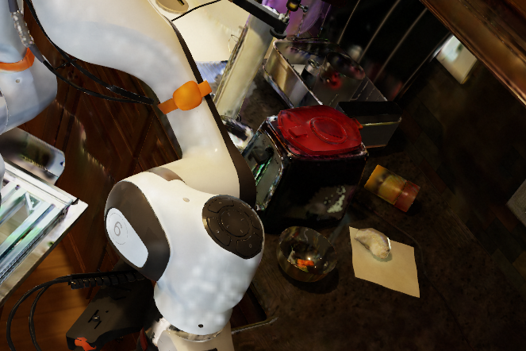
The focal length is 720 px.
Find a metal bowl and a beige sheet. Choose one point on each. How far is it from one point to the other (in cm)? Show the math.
Metal bowl: at (326, 260), depth: about 142.7 cm
Beige sheet: at (389, 270), depth: about 152.5 cm
Difference in the image plane: about 14.3 cm
Depth difference = 152.5 - 142.7 = 9.8 cm
Straight-line distance = sqrt(difference in the image plane^2 + depth difference^2) = sqrt(14.3^2 + 9.8^2) = 17.3 cm
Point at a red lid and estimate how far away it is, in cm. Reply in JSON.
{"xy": [330, 133], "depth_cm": 146.2}
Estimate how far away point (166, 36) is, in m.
0.773
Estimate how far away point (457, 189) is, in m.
1.765
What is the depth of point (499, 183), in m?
1.665
